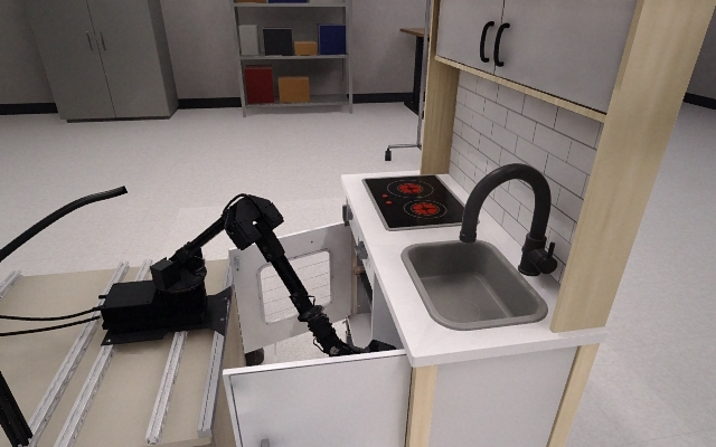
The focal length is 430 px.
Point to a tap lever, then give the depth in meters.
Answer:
(549, 260), 0.668 meters

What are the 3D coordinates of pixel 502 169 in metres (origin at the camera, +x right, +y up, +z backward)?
(0.210, 0.079, -0.629)

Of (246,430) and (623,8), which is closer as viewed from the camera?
(623,8)

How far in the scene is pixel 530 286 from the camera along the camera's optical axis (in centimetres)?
68.2

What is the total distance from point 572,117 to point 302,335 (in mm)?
1073

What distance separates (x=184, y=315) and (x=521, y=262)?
0.668 meters

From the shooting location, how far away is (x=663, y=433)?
1115 mm

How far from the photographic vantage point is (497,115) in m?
0.856

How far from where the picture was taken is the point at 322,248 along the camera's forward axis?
44.39 inches

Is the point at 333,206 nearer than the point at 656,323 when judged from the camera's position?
No

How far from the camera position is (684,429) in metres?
1.125

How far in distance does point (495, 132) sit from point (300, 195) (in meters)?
1.694

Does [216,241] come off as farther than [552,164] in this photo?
Yes

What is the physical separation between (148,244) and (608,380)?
6.064ft

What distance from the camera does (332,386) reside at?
59.3 cm

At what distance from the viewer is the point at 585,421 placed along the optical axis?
1.144 meters

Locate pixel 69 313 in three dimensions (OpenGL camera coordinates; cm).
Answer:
(-65.2, -20.4, -98.3)

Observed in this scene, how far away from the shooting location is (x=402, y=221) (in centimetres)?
88.1
